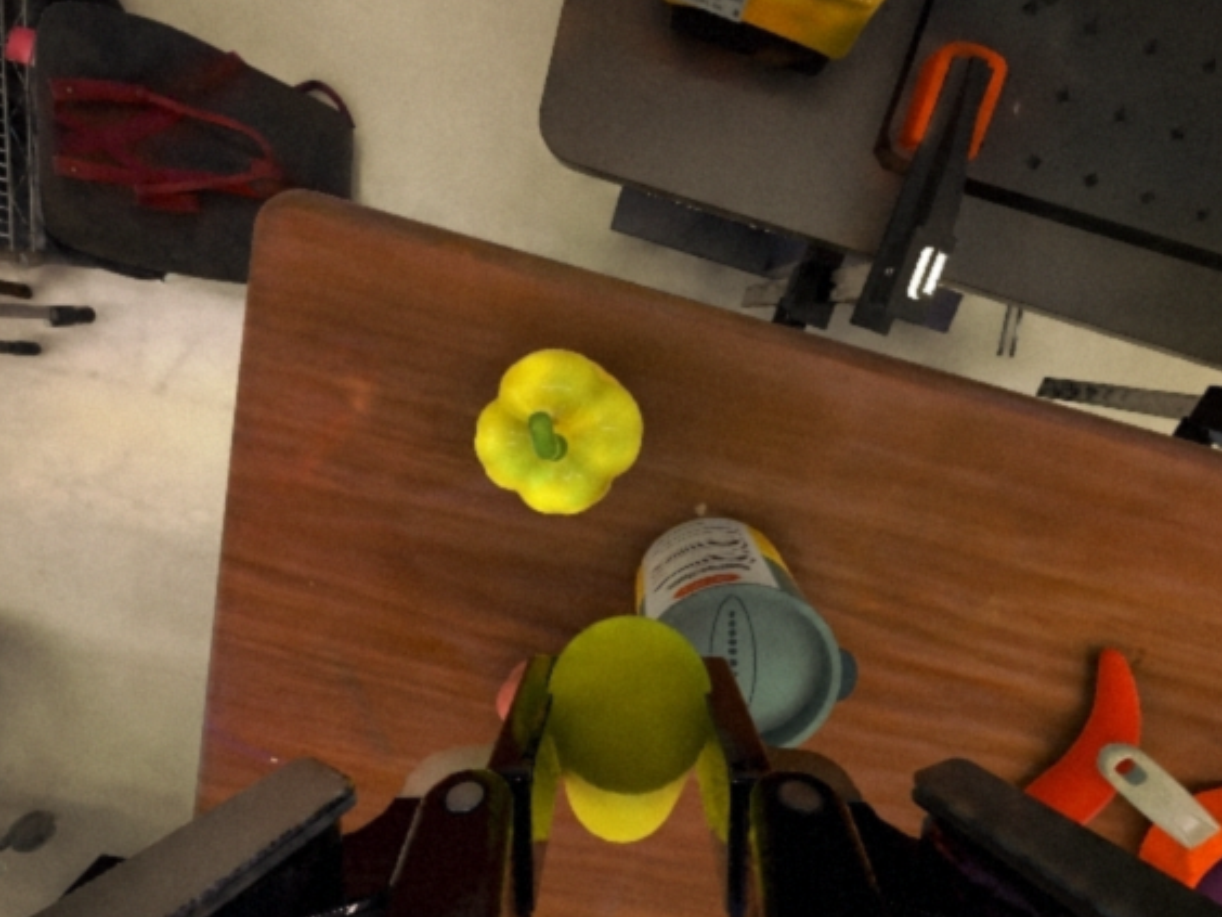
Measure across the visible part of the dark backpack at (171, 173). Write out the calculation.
Physical size ≈ 31.3 cm
Edge pixels: (137, 266), (218, 47)
Size in pixels = √((218 - 137)² + (266 - 47)²) = 233 px
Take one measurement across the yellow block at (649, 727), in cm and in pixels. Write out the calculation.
Physical size ≈ 2.7 cm
Edge pixels: (550, 732), (708, 725)
Size in pixels = √((708 - 550)² + (732 - 725)²) = 158 px
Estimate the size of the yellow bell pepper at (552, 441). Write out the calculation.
Physical size ≈ 4.5 cm
Edge pixels: (518, 494), (602, 368)
Size in pixels = √((602 - 518)² + (494 - 368)²) = 151 px
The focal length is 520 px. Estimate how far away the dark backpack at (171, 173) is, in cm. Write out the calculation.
Distance from the camera = focal length · physical size / size in pixels = 520 · 31.3 / 233 = 69.9 cm
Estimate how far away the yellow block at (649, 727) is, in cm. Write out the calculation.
Distance from the camera = focal length · physical size / size in pixels = 520 · 2.7 / 158 = 8.9 cm
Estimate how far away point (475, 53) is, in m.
0.85
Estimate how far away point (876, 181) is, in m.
0.23
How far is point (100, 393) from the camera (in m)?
0.98
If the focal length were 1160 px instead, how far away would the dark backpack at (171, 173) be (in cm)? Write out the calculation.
Distance from the camera = focal length · physical size / size in pixels = 1160 · 31.3 / 233 = 155.8 cm
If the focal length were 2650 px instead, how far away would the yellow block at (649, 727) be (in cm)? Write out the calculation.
Distance from the camera = focal length · physical size / size in pixels = 2650 · 2.7 / 158 = 45.3 cm
